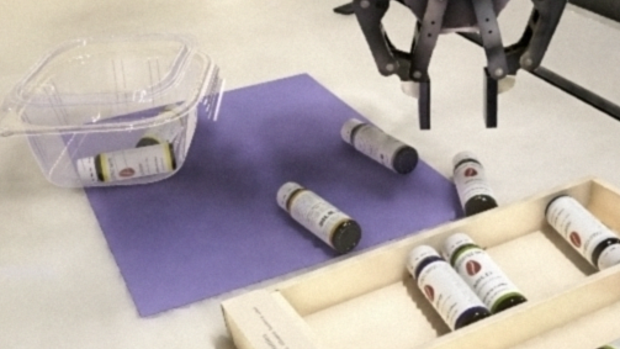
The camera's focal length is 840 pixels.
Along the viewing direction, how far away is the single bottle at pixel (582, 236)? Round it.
54 cm.
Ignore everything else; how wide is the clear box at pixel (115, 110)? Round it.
18 cm.
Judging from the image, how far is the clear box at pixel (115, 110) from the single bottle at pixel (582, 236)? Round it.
46 cm.
